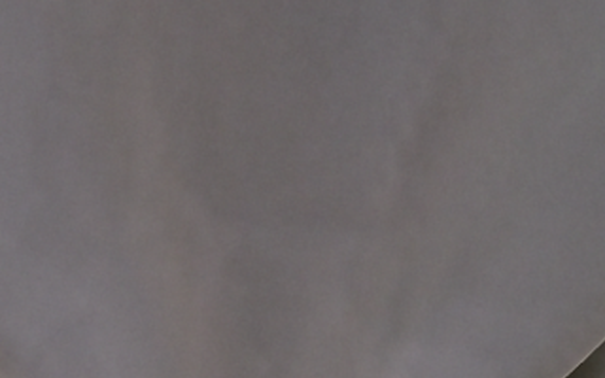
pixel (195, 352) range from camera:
8cm
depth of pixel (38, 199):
7cm
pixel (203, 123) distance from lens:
7cm
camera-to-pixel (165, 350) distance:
8cm
